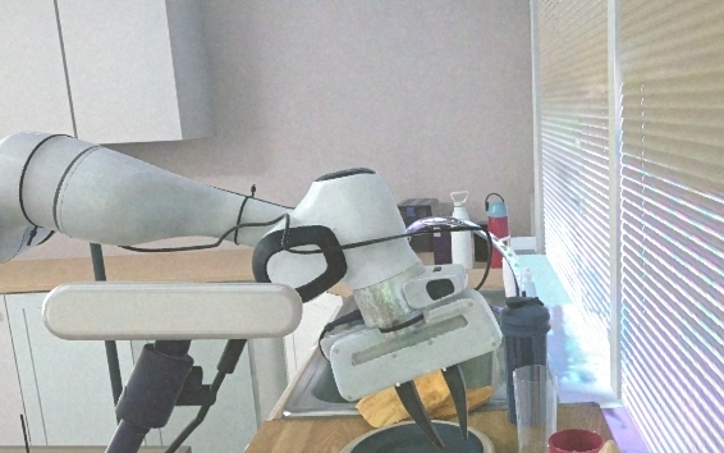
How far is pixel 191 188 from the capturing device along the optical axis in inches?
34.92

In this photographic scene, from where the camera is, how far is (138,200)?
82.7cm

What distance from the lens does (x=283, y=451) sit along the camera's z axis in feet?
4.085

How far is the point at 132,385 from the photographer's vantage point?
372 mm

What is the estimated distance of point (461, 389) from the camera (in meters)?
0.799

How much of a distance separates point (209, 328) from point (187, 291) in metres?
0.022

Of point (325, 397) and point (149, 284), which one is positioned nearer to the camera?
point (149, 284)

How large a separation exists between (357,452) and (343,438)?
4.57 inches

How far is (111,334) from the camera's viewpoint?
37.0cm

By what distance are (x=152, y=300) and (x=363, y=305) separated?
43.2cm

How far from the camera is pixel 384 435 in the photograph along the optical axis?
120.2 centimetres

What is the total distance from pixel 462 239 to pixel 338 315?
65.6cm

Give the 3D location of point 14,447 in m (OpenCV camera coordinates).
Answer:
(-0.778, 0.507, 1.732)

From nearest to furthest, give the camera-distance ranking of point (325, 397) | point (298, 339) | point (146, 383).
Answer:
point (146, 383)
point (325, 397)
point (298, 339)

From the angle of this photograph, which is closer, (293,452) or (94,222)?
(94,222)

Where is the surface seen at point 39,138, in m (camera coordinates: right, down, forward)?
(-0.354, -0.097, 0.848)

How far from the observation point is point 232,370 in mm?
388

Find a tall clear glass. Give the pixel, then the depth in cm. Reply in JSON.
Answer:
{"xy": [527, 390], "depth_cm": 106.6}
